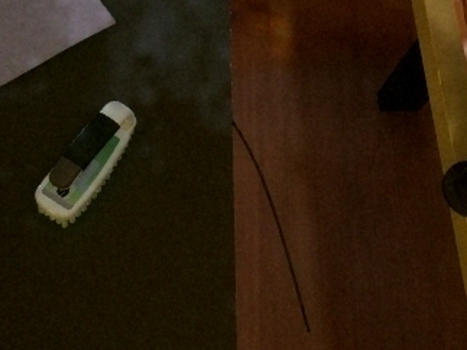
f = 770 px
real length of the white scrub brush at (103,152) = 4.1 inches
